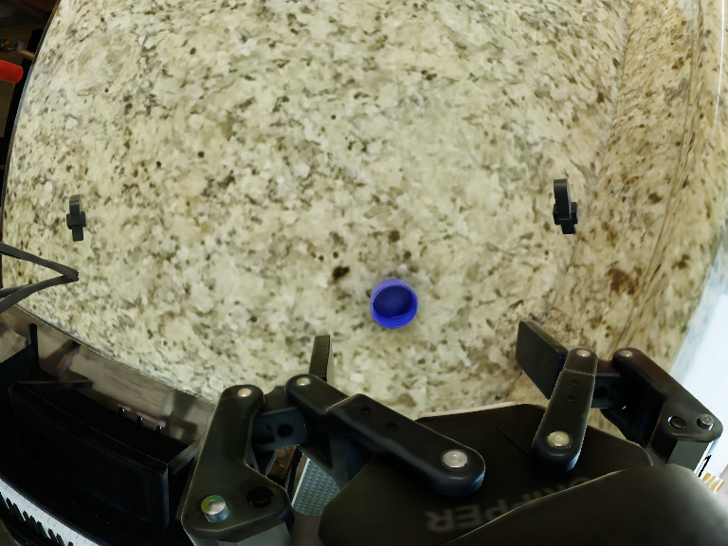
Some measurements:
The distance between the lens and the point at (49, 242) is 21 cm.
From the point at (49, 242) to the purple bottle cap at (391, 314) it is 28 cm.
Between the point at (643, 425) and the purple bottle cap at (391, 314), the one that comes first in depth is the point at (643, 425).
Seen from the camera, the point at (318, 249) lies at a depth of 22 cm.
From the look of it, the point at (422, 270) is 23 cm from the camera.
